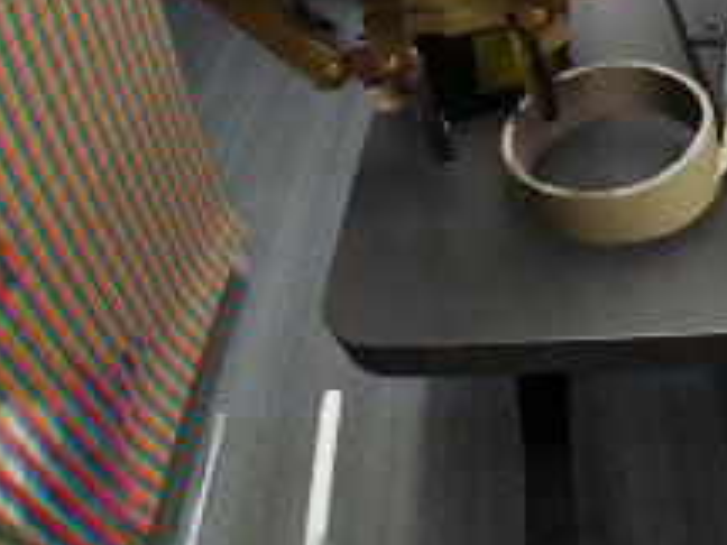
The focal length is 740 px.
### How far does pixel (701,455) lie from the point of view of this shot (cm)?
105.8cm from the camera.

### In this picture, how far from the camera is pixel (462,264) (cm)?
26.9cm, roughly.

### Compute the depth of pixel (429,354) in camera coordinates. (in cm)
It's about 25.0cm away.

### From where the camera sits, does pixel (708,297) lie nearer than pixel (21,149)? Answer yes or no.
yes

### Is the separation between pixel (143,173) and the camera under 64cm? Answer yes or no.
no

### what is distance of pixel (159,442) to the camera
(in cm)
That's 109.1cm.

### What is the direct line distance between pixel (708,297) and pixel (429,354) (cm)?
The distance is about 9.8cm.

